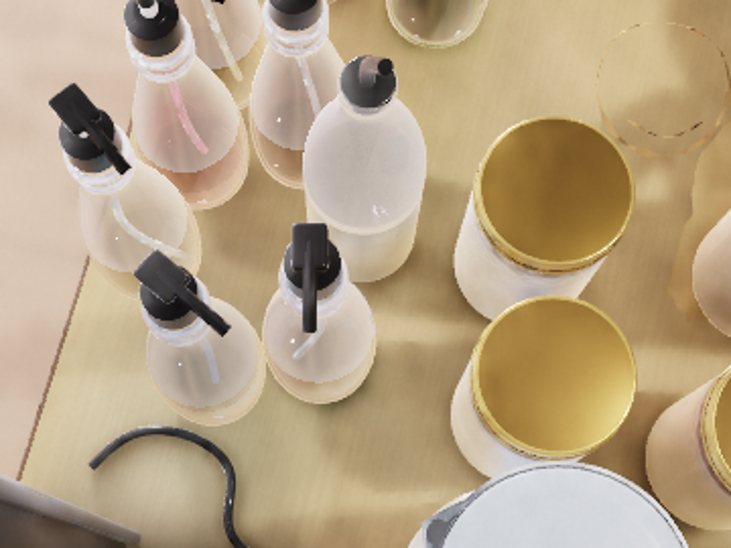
What's the distance from my viewpoint to the point at column 650, row 317? Answer: around 0.943 meters
Pick the farther one: the point at column 468, row 82 or the point at column 725, row 423. Answer: the point at column 468, row 82
Would you say the frosted pourer bottle located at column 378, row 171 or the point at column 76, row 287 is farther from the camera? Answer: the point at column 76, row 287
Depth estimate for the pump bottle located at column 200, row 153, please. Answer: around 0.849 meters
Estimate depth: the point at column 76, row 427. Answer: around 0.919 meters
How far back from the lens is the point at column 141, row 368? Answer: around 0.929 meters
Tell me how far into the scene the point at column 648, row 193 sits, measured from the camera. Answer: around 0.963 meters
